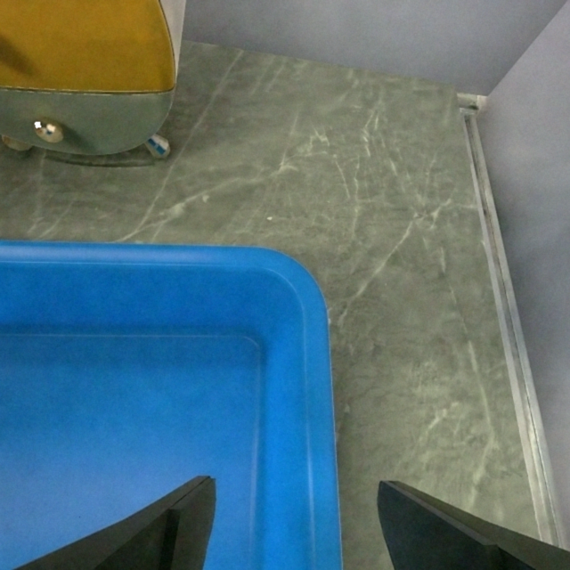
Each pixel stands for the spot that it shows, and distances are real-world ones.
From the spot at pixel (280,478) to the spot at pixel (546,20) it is 59.0 cm.
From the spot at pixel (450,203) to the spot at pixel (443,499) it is 32.0 cm.
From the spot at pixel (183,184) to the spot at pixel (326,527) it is 32.7 cm.
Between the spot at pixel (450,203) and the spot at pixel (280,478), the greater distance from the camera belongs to the spot at pixel (450,203).
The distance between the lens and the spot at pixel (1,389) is 23.4 cm.
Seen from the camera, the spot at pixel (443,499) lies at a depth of 24.5 cm.
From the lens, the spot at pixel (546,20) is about 34.5 cm away.
